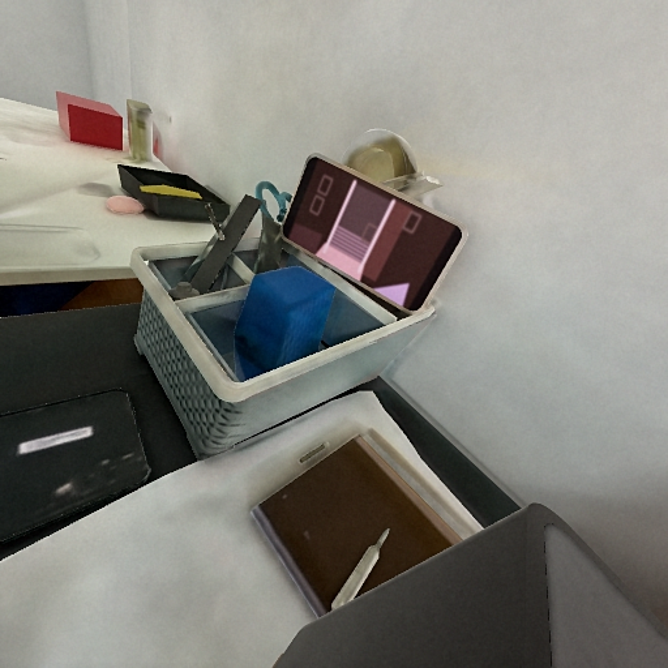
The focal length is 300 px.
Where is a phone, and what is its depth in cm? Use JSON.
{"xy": [371, 218], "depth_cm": 27.1}
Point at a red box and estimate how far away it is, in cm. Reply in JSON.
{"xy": [103, 132], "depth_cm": 64.3}
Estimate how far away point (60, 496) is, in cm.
16.1
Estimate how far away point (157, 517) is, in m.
0.168
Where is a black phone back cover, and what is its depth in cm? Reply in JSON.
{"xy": [97, 441], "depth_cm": 18.9}
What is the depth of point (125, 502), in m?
0.169
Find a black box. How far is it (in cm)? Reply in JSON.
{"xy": [149, 189], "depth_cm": 42.5}
